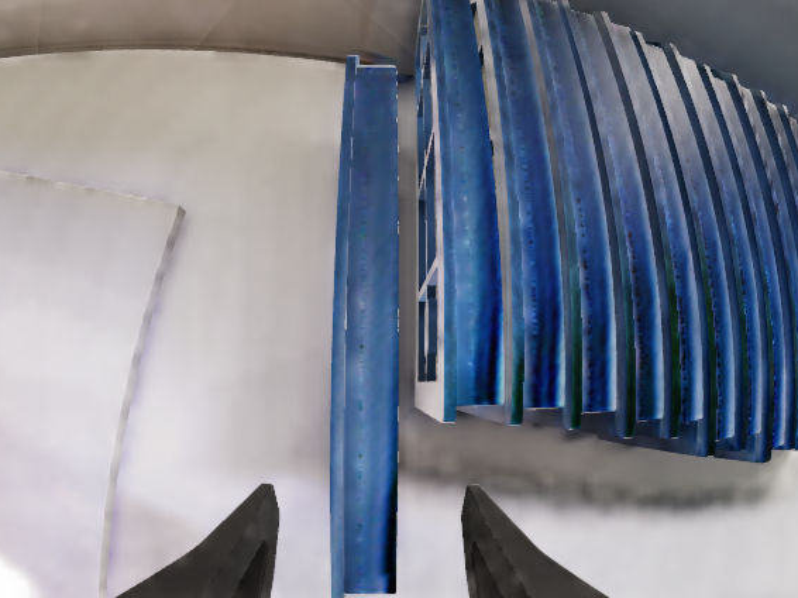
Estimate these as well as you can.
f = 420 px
How far is the spot at 485,343 displaced sideways from the gripper fingers? Answer: Right by 0.034 m
How much up or down, in tool terms, separates the jaws' aim from the spot at 485,343? Answer: Up by 0.029 m
Which horizontal and vertical shift centers the end effector on the spot at 619,71? Answer: Right by 0.108 m; up by 0.121 m
Approach-axis distance from fingertips to the spot at 485,343, please. Answer: 0.035 m
left or right to line up w/ the spot at 673,155? Answer: Right
Tell me how much farther the gripper must advance to line up with the spot at 673,155. Answer: 0.074 m
If the gripper moves 0.066 m in the direction it points, is it still short of the spot at 619,71, or not? Answer: Yep
